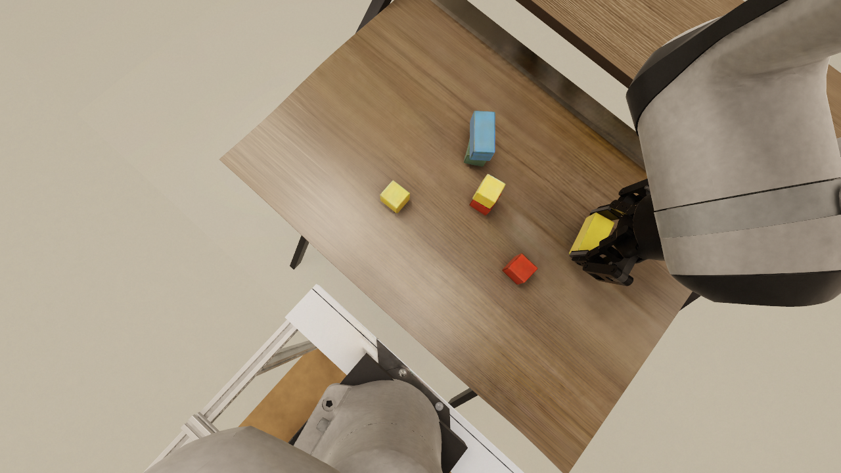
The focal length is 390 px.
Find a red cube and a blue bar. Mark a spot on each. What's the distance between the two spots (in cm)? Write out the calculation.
Red cube: at (526, 267), depth ~ 51.6 cm
Blue bar: at (486, 121), depth ~ 52.2 cm
Gap in the image plane ~ 20.4 cm
Depth gap = 52.2 - 51.6 = 0.6 cm
Total distance = sqrt(gap in the image plane**2 + depth gap**2) = sqrt(20.4**2 + 0.6**2) = 20.4 cm
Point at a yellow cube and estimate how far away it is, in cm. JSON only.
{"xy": [483, 197], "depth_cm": 50.5}
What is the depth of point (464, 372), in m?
0.512
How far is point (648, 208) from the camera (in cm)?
39.0
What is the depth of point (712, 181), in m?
0.224
